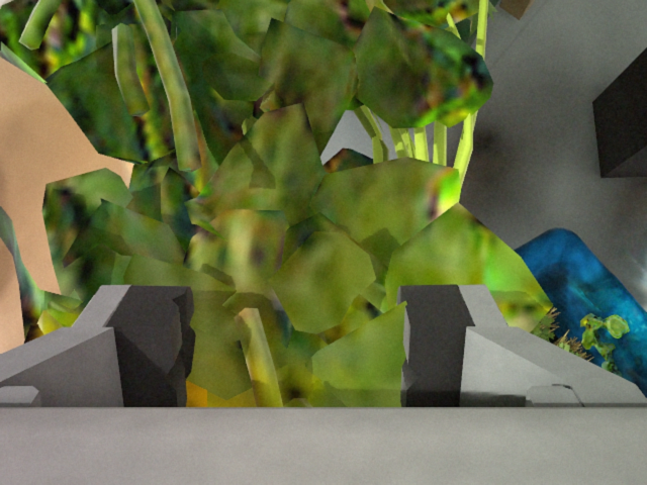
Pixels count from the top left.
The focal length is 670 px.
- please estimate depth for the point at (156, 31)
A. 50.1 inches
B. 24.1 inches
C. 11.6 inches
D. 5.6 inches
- D.
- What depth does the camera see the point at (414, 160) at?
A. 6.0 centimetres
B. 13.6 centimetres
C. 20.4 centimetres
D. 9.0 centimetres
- B.
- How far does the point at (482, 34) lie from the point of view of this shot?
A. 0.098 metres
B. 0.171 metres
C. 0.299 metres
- B.
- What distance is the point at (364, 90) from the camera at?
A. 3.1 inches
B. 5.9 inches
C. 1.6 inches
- B.
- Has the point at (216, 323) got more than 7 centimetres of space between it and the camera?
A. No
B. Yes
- B.
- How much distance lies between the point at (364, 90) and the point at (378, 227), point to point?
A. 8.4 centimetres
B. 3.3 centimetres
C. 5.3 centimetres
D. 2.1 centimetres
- B.
